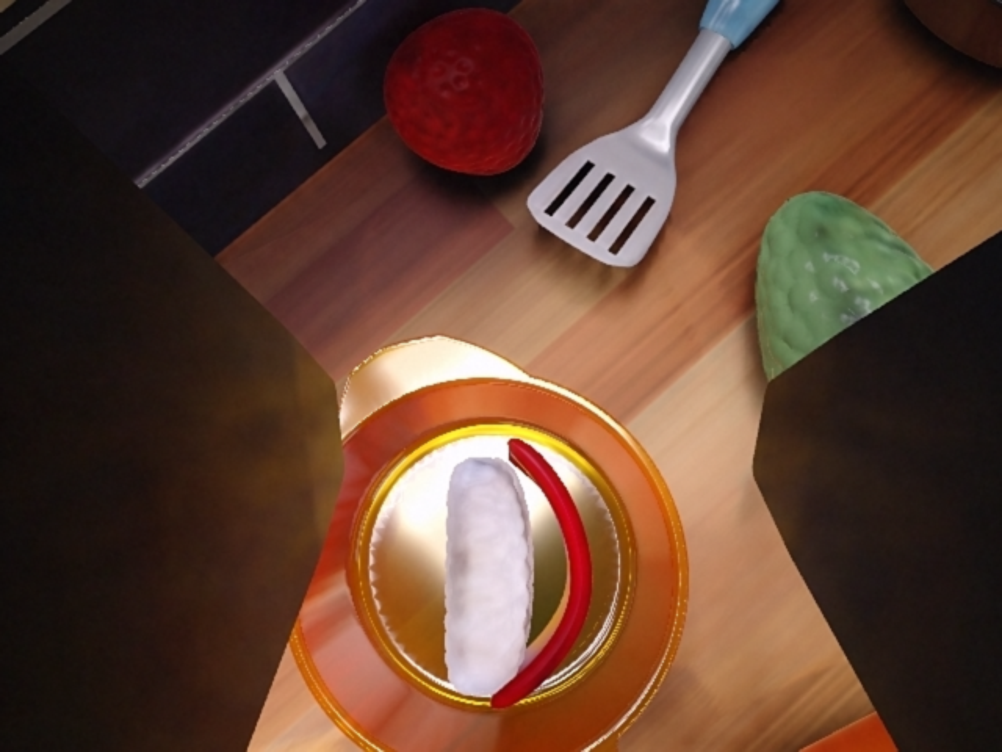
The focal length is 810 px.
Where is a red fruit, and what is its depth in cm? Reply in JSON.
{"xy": [464, 83], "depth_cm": 18.3}
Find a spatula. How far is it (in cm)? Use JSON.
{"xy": [653, 144], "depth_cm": 21.7}
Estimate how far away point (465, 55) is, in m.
0.183
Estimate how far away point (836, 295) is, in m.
0.171
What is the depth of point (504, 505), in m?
0.174
